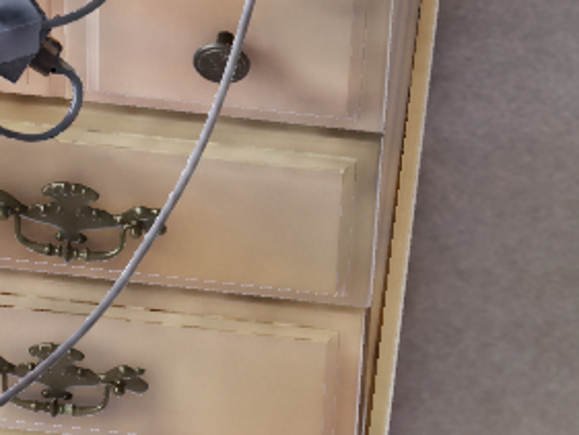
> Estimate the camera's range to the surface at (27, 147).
8.7 ft
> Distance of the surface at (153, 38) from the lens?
8.4 ft
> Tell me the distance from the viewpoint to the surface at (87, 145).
8.6 ft
